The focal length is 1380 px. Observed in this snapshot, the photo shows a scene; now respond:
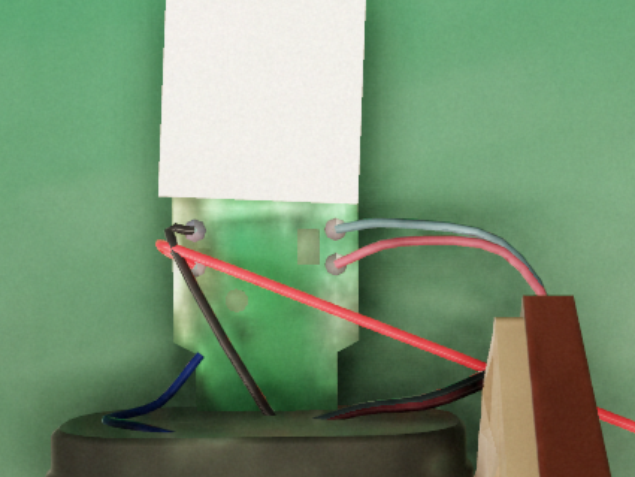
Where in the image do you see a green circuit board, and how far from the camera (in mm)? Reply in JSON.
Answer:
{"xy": [254, 263], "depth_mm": 118}

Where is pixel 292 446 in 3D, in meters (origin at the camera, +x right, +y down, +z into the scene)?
(-0.002, 0.015, 0.102)

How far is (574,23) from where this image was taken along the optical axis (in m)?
0.121

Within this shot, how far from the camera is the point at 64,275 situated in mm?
123

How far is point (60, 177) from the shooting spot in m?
0.123

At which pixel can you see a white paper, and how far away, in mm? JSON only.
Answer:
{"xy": [271, 103], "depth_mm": 116}

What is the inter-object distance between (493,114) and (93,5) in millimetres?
37

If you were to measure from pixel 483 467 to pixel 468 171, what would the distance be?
32 millimetres

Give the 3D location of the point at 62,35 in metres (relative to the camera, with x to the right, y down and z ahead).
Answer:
(-0.023, -0.018, 0.123)

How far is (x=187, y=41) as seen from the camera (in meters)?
0.116

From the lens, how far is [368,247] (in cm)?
11.6

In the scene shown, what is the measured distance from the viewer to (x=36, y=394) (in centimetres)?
12.4

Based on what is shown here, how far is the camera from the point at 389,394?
0.122 meters

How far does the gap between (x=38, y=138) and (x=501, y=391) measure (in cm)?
5.3

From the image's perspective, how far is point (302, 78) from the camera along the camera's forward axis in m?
0.116
